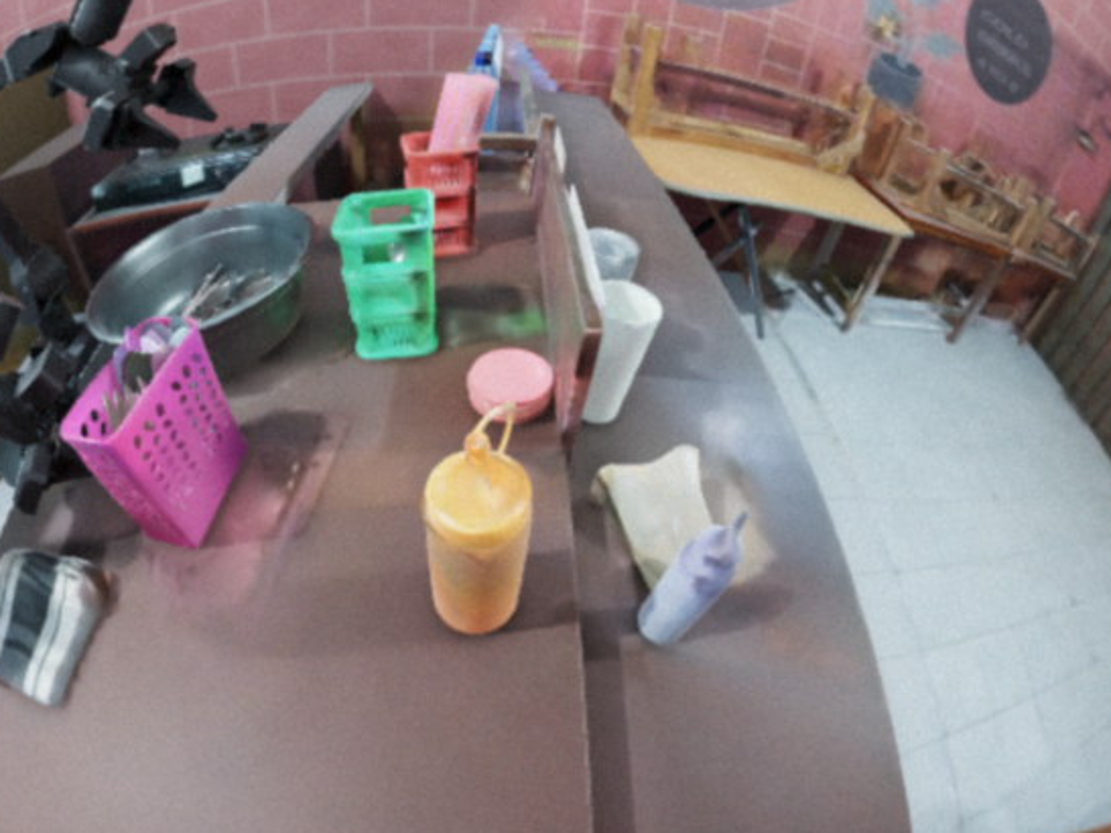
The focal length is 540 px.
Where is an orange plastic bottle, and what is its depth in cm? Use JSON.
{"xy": [482, 600], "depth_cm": 34.5}
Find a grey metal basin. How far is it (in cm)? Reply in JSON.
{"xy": [234, 234], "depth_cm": 64.4}
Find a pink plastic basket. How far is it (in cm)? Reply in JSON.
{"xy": [183, 464], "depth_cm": 39.3}
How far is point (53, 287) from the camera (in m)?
0.538
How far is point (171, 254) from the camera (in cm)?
60.9
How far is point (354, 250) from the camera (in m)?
0.483
